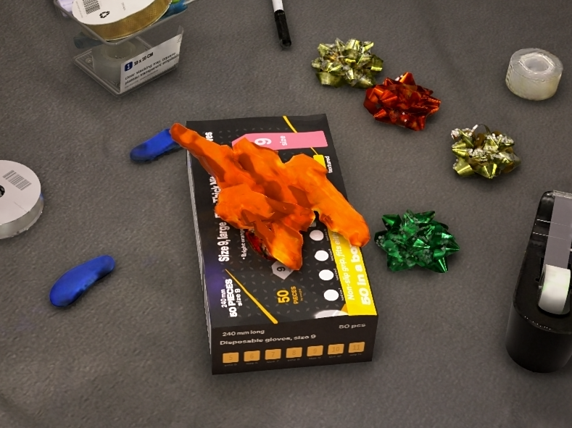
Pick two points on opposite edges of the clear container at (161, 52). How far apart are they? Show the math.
Real size ≈ 12.1 cm
Edges: (61, 27), (178, 59)
Size in the image = √((178 − 61)² + (59 − 27)²) = 121 px
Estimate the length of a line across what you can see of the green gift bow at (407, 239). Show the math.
Real size ≈ 7.2 cm
Edges: (374, 239), (455, 241)
Size in the image = √((455 − 374)² + (241 − 239)²) = 81 px
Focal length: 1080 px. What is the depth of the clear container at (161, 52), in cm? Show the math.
Depth = focal length × real size ÷ size in the image = 1080 × 12.1 ÷ 121 = 108.0 cm
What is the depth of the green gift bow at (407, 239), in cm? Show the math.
Depth = focal length × real size ÷ size in the image = 1080 × 7.2 ÷ 81 = 96.0 cm
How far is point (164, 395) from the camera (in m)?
0.848
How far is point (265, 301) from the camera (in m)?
0.843
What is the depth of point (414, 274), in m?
0.947
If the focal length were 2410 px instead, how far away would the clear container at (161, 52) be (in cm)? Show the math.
Depth = focal length × real size ÷ size in the image = 2410 × 12.1 ÷ 121 = 241.0 cm
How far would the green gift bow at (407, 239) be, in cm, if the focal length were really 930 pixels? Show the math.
Depth = focal length × real size ÷ size in the image = 930 × 7.2 ÷ 81 = 82.7 cm
